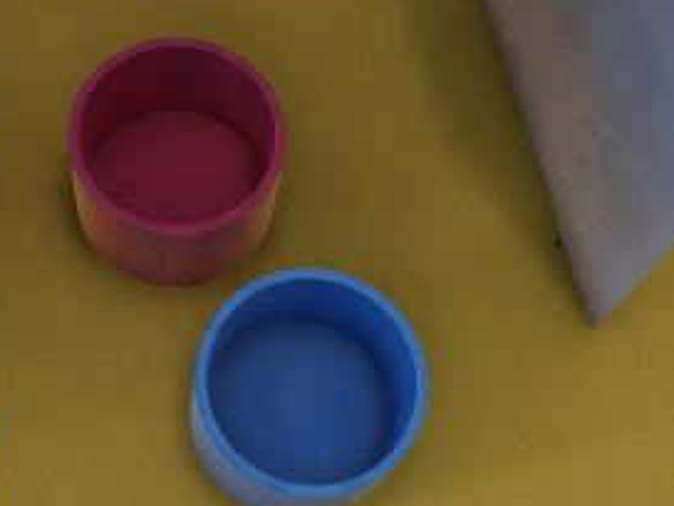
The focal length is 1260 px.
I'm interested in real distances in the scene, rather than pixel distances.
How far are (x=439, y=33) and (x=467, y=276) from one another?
113mm

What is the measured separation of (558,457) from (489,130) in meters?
0.140

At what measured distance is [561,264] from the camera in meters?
0.523

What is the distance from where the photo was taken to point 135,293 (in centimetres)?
49.4

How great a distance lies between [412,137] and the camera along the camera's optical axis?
0.534 meters

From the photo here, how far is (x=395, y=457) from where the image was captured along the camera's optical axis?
0.430 metres

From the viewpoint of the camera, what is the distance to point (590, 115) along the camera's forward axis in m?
0.472

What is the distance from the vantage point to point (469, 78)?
54.8cm

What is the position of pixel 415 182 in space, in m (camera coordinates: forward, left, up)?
(0.527, -0.032, 0.030)

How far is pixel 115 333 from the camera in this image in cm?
48.7

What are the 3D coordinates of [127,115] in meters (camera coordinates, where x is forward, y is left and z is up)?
(0.508, 0.086, 0.056)

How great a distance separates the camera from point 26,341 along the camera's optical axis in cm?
48.1
